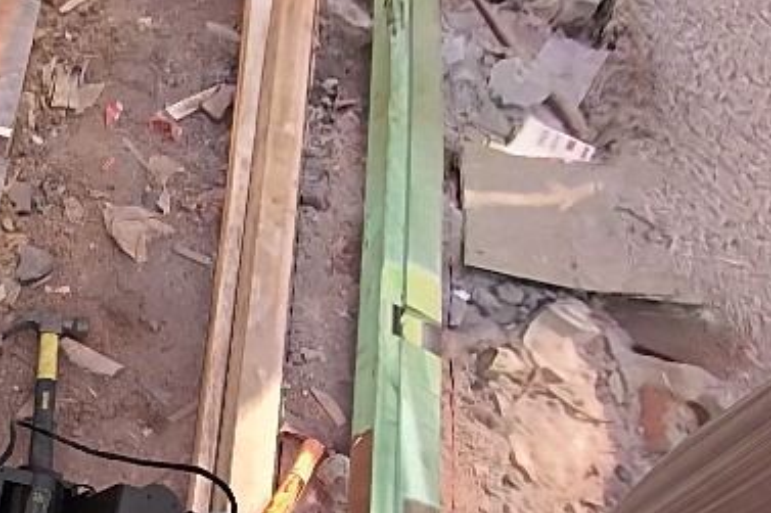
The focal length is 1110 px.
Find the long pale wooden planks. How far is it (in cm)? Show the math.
Pixel: (268, 13)
Edge pixels: (233, 125), (302, 131)
Size in pixels = sqrt((302 - 233)^2 + (131 - 125)^2) = 69 px
Actual size ≈ 10.5 cm
Depth = focal length * actual size / size in pixels = 1110 * 10.5 / 69 = 168.9 cm
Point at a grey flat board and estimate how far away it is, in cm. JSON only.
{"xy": [516, 191], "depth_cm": 186.1}
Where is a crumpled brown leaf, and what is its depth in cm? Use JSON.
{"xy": [127, 236], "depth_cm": 158.5}
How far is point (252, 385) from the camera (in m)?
1.41
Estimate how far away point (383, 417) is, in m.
1.44
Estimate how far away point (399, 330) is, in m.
1.54
